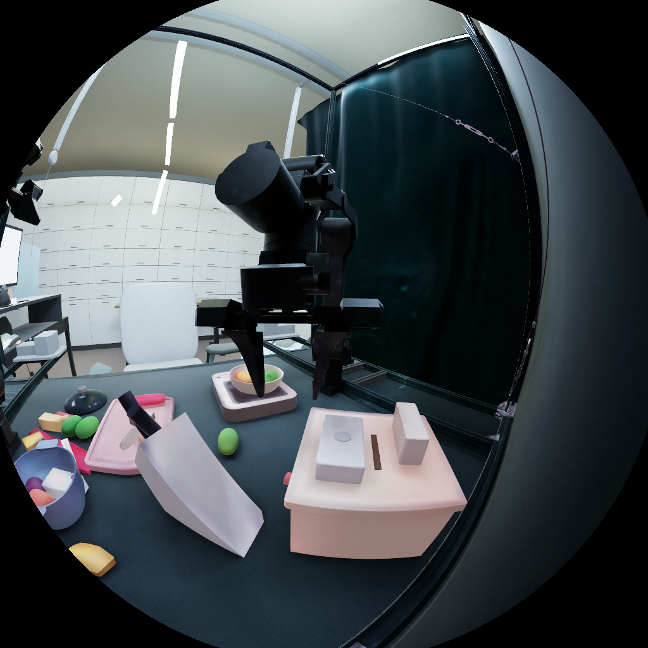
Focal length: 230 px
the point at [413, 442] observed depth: 7.0 inches.
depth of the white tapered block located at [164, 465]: 5.8 inches.
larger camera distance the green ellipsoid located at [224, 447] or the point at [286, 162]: The green ellipsoid located at [224, 447].
